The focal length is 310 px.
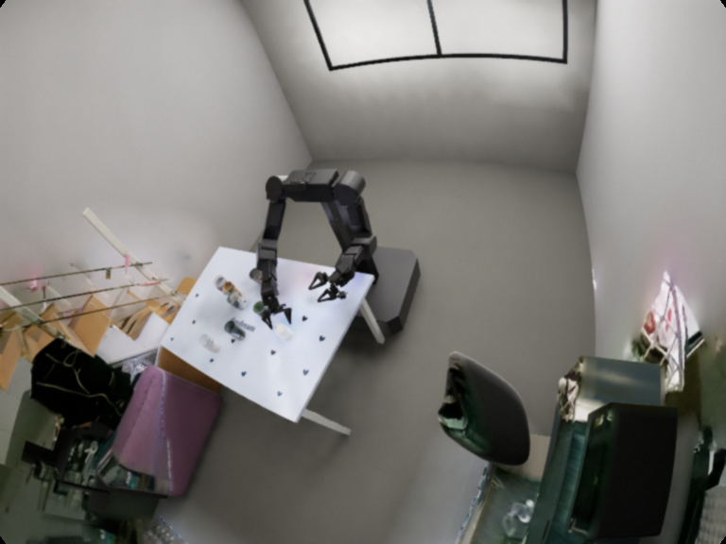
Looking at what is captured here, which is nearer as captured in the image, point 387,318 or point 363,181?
point 363,181

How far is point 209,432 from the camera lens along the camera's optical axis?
6.376 feet

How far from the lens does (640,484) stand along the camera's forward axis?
481mm

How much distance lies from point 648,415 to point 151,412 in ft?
7.958

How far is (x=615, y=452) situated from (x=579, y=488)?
0.616 ft

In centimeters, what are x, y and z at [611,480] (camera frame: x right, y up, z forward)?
(70.6, -59.3, 53.3)

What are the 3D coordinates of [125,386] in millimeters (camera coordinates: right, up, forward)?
(-1480, -715, 1435)

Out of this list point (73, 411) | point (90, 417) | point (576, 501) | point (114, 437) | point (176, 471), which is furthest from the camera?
point (176, 471)

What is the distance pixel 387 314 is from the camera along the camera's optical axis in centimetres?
199.4

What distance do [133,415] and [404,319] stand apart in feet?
6.273

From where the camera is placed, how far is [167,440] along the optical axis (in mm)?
1577

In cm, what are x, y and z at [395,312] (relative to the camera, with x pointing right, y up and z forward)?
(21.2, -26.1, 199.0)

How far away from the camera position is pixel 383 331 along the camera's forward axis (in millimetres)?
2109

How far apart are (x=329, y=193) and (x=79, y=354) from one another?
1624mm

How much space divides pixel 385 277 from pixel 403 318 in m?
0.320

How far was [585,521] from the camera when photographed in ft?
1.646

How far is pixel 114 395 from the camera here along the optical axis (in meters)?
1.354

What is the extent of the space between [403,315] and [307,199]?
1.050 meters

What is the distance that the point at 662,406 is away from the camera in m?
0.582

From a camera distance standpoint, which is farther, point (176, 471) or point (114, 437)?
point (176, 471)

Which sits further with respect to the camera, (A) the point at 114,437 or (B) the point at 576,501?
(A) the point at 114,437

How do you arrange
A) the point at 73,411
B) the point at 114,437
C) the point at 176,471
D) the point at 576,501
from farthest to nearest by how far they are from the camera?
the point at 176,471, the point at 114,437, the point at 73,411, the point at 576,501

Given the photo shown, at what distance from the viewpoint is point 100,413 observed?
1224mm
